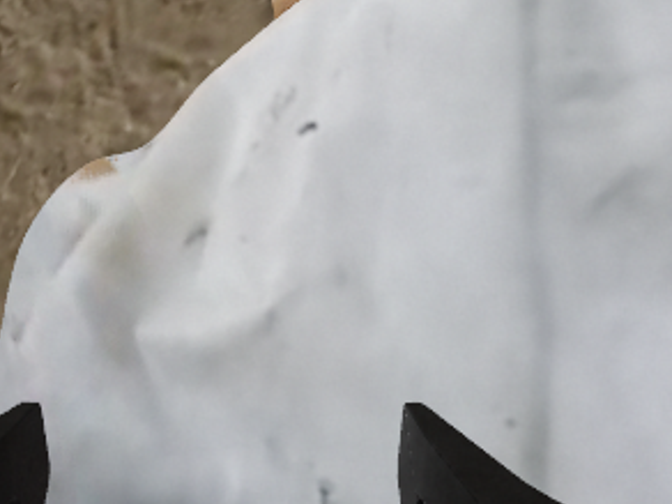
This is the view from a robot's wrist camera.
**Which sits in front relative to the camera, the spot at <17, 304> or the spot at <548, 51>?**
the spot at <548, 51>

**Tell me how far into the scene the spot at <159, 139> sits, measured from the camera. I need it in inches.**
about 11.9 inches

**Depth ordering question: the spot at <84, 295> in front of the spot at <212, 10> relative to the camera?**
yes

**the spot at <643, 323> further from lens than the spot at <194, 228>**
no

**Give the 3D distance separating the spot at <212, 10> and the spot at <548, 51>. I need it in inches.**
about 10.6 inches

